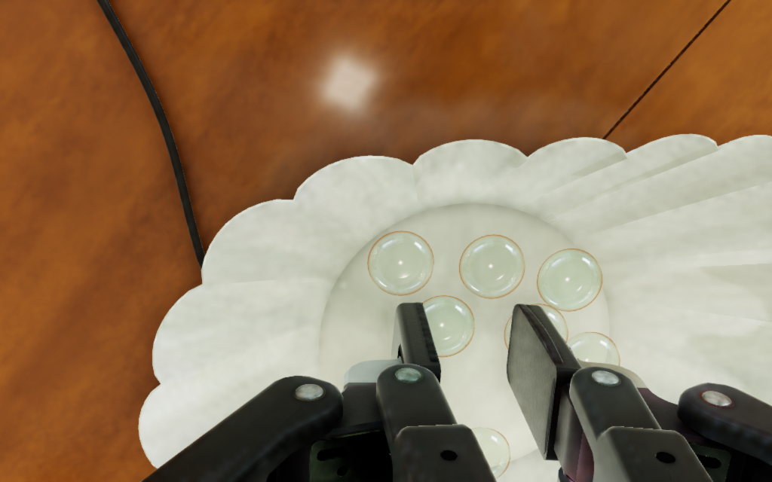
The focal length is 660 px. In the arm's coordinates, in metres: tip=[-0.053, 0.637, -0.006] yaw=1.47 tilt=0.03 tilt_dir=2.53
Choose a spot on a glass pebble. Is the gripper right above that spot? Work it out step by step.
Glass pebble: pixel (491, 266)
Going straight down, the gripper lands at: (458, 321)
Offset right in the image ≈ 0.007 m
Offset up in the image ≈ 0.016 m
Image right, in the arm's axes = (cos(yaw), sin(yaw)) = (cos(1.47), sin(1.47)) = (0.101, 0.995)
Image up, in the arm's axes = (-sin(yaw), cos(yaw)) = (-0.995, 0.101)
Move = offset right × image right + offset up × image up = 0.007 × (0.101, 0.995) + 0.016 × (-0.995, 0.101) = (-0.015, 0.009) m
Goal = tip + move = (-0.053, 0.637) + (-0.015, 0.009) = (-0.068, 0.646) m
Length of the move = √((-0.015)² + 0.009²) = 0.017 m
Lined up (within 0.02 m)? 0.017 < 0.02, so yes
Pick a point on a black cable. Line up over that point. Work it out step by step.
Black cable: pixel (127, 45)
Going straight down, the gripper lands at: (458, 321)
Offset right in the image ≈ -0.085 m
Offset up in the image ≈ 0.067 m
Image right, in the arm's axes = (cos(yaw), sin(yaw)) = (cos(1.47), sin(1.47)) = (0.101, 0.995)
Image up, in the arm's axes = (-sin(yaw), cos(yaw)) = (-0.995, 0.101)
Move = offset right × image right + offset up × image up = -0.085 × (0.101, 0.995) + 0.067 × (-0.995, 0.101) = (-0.075, -0.078) m
Goal = tip + move = (-0.053, 0.637) + (-0.075, -0.078) = (-0.128, 0.559) m
Length of the move = √((-0.075)² + (-0.078)²) = 0.108 m
Lined up to begin with (within 0.02 m)? 0.108 ≥ 0.02, so no
